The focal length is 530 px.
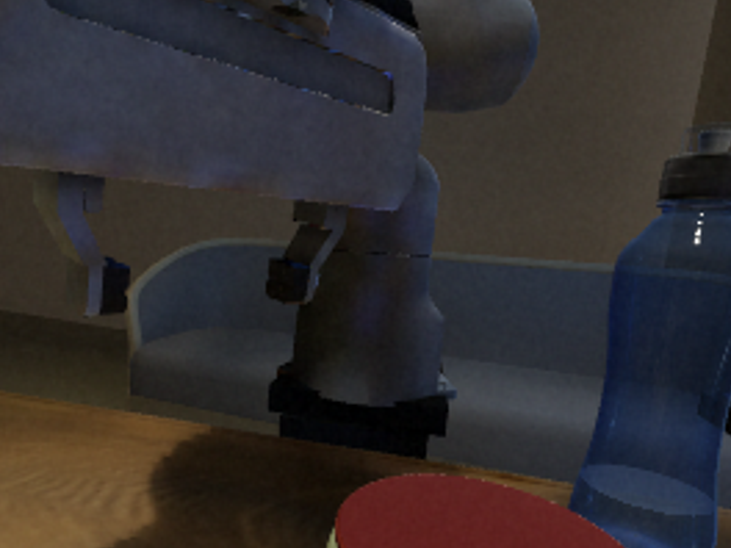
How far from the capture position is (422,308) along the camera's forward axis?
0.523m

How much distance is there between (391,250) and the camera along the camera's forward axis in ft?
1.637

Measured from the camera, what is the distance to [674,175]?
312 millimetres

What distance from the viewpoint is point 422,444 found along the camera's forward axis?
1.588 feet

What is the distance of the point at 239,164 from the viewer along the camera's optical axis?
0.603 ft

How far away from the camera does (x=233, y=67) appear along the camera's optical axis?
0.175m

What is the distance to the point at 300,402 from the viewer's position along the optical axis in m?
0.501

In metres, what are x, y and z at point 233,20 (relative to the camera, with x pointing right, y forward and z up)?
(-0.047, 0.175, 0.077)

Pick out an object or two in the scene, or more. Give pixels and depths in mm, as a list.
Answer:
- red round coaster [455,546]: 155 mm
- blue water bottle [660,507]: 294 mm

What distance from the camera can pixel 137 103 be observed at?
151 millimetres

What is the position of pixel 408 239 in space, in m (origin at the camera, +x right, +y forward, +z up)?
(0.023, 0.505, 0.022)
